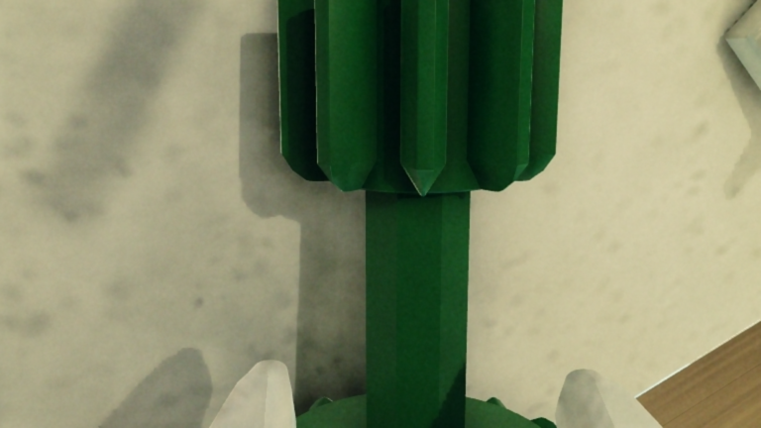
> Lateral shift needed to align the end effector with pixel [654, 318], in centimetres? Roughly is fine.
6 right
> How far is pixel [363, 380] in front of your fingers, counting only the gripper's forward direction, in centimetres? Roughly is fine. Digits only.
3
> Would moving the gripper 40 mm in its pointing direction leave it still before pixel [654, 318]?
yes
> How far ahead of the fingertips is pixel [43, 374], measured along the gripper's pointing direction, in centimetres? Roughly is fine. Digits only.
2
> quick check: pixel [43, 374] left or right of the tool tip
left
